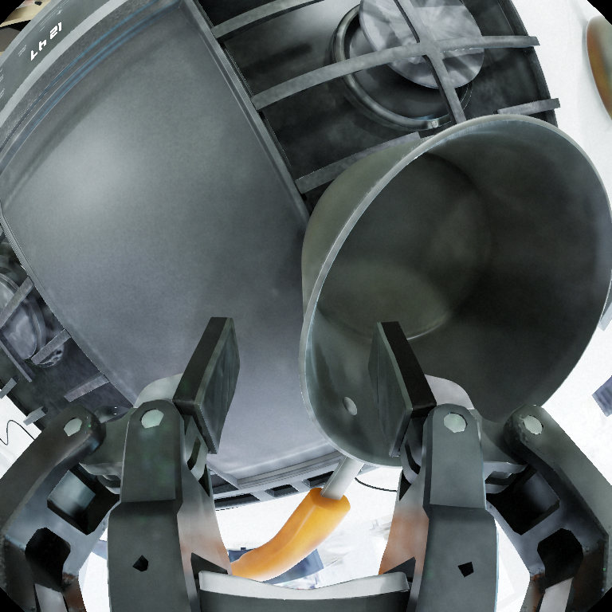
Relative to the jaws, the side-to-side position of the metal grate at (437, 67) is 8.9 cm right.
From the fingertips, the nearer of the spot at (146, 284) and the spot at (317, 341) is the spot at (317, 341).
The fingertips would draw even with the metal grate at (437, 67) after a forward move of 11.4 cm.
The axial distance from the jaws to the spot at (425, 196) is 10.7 cm.
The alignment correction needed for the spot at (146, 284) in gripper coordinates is 11.7 cm left and 2.3 cm down.
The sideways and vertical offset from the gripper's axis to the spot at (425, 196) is 8.1 cm right and 3.6 cm up.
